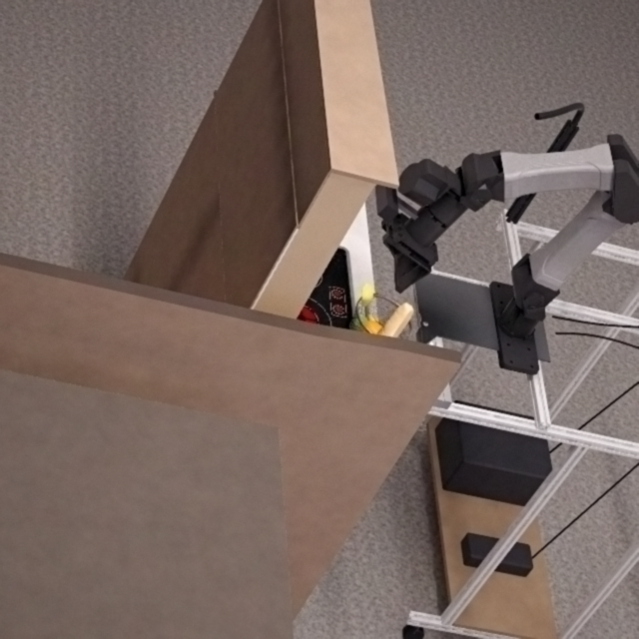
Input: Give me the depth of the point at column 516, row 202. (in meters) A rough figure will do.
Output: 4.2 m
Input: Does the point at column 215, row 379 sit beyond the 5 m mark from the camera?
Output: no
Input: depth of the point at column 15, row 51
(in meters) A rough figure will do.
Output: 5.0 m
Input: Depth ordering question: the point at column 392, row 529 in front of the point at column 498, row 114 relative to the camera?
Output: yes
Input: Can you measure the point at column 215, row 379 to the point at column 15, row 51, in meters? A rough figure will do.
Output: 1.6 m
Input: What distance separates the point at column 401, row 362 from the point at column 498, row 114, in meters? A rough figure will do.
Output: 2.0 m
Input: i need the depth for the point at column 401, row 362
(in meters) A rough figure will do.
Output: 3.7 m
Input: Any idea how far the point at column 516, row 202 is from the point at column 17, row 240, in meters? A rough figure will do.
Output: 1.1 m
